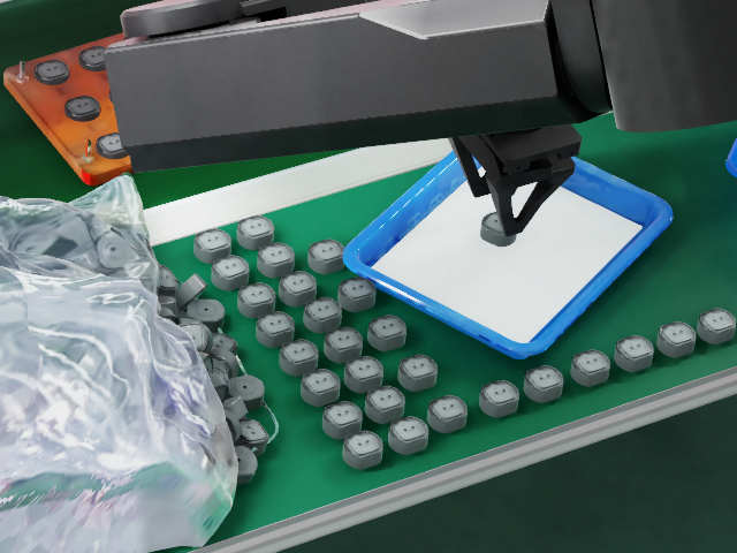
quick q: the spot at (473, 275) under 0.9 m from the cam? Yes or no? No
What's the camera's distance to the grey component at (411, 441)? 2.07 m
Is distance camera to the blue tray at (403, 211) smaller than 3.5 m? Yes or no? Yes
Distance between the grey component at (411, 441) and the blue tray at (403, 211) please 0.24 m
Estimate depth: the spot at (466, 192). 2.30 m
